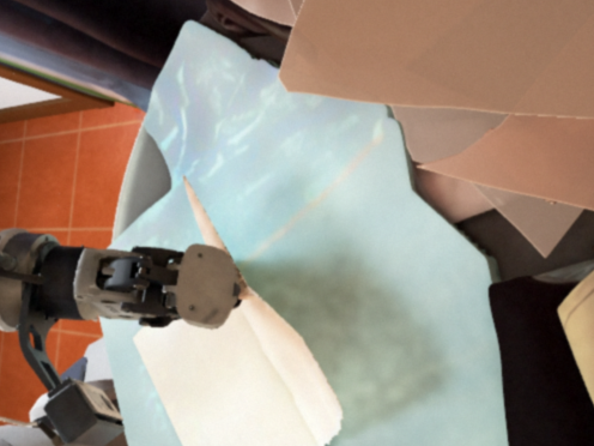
distance between the dark bag at (216,1) and the creased paper sheet at (260,423): 16.6 inches
pixel (19,79) distance from pixel (113,128): 11.6 inches
the dark bag at (216,1) depth from viewpoint: 26.5 inches
the creased paper sheet at (260,423) depth: 23.8 inches
depth at pixel (430,309): 20.9 inches
